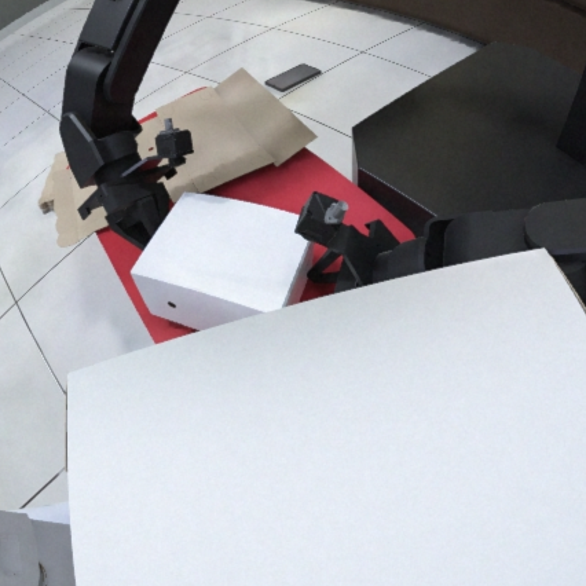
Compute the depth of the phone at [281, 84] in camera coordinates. Around 1006 mm.
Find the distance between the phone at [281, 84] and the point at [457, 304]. Around 1083 mm.
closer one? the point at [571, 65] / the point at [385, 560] The point at [385, 560].
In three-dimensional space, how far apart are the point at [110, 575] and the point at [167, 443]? Around 34 mm.
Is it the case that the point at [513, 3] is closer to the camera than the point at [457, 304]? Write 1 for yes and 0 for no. 0
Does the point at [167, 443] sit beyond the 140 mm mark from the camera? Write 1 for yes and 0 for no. 0
